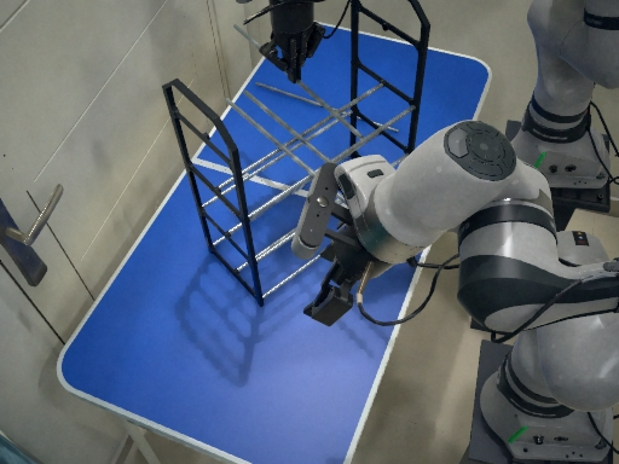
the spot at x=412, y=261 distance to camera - 0.71 metres
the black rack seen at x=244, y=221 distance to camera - 1.07 metres
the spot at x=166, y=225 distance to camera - 1.43 metres
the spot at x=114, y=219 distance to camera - 1.52 metres
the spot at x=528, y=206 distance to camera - 0.64 metres
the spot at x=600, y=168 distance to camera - 1.41 metres
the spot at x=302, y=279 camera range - 1.34 metres
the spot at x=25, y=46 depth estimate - 1.10 metres
